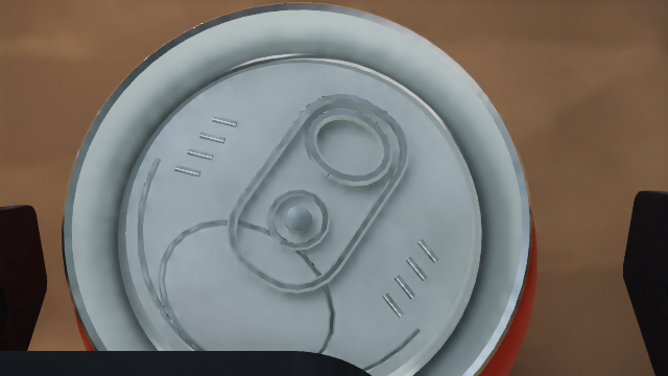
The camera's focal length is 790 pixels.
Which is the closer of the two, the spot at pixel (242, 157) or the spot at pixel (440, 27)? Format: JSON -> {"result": "spot at pixel (242, 157)"}
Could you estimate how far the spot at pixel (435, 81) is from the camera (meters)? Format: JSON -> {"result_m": 0.100}
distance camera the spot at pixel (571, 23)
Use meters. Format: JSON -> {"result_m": 0.232}
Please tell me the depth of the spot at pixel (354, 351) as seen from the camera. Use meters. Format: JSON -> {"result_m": 0.091}
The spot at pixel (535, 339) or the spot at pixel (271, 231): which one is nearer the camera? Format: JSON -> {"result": "spot at pixel (271, 231)"}
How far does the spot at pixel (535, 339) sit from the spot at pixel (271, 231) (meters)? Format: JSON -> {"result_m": 0.133}
